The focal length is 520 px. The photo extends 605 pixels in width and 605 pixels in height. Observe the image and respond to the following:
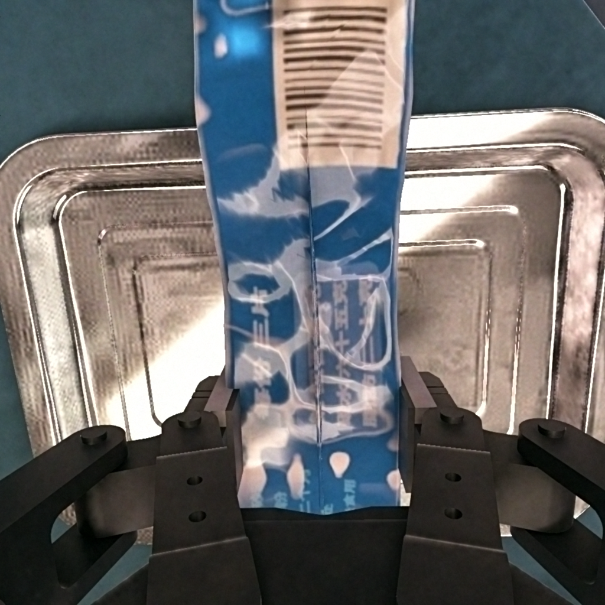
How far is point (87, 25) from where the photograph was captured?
0.199 m

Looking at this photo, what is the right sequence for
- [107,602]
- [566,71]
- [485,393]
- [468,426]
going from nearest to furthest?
[107,602], [468,426], [566,71], [485,393]

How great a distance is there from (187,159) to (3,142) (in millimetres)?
82

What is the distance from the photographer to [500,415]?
236mm

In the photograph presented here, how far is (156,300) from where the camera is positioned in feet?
0.739

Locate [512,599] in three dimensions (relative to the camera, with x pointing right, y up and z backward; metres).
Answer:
(0.022, -0.031, -0.054)

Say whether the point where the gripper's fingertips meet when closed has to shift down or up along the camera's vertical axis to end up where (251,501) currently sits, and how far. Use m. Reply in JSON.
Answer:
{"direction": "down", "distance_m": 0.025}

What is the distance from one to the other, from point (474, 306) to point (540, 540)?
0.132 meters

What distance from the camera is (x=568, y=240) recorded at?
213mm

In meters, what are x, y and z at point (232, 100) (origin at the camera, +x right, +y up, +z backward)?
(-0.015, 0.043, -0.110)

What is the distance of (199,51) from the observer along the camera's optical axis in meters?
0.108

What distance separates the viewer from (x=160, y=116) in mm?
207

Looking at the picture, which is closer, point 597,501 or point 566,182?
point 597,501

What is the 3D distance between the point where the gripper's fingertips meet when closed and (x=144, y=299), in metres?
0.108

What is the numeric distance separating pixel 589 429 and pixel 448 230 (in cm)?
10.3

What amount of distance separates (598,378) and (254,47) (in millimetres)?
187

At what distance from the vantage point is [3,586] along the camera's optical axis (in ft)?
0.259

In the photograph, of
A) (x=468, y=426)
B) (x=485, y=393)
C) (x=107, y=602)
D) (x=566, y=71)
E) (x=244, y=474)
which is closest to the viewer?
(x=107, y=602)

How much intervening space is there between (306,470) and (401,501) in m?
0.122

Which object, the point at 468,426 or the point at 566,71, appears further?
the point at 566,71

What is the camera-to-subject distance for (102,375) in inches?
9.31

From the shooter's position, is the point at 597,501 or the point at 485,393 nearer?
the point at 597,501

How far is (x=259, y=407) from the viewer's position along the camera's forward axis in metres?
0.130

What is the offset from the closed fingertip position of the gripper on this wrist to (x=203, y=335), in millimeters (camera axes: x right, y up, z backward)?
(-48, 12, -78)

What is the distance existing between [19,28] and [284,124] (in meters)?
0.154

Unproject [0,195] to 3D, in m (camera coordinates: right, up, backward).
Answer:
(-0.115, 0.041, -0.197)

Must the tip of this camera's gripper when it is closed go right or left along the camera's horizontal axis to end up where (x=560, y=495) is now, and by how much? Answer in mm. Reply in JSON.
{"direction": "right", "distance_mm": 45}
